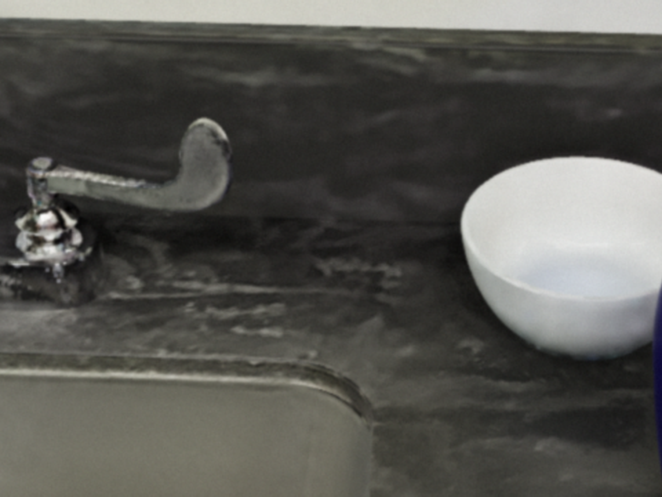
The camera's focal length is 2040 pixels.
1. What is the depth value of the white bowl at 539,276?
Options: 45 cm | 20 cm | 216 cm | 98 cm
98 cm
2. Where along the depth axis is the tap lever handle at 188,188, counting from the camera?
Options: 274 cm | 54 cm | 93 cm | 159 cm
93 cm
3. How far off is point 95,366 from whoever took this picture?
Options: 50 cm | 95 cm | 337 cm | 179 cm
95 cm
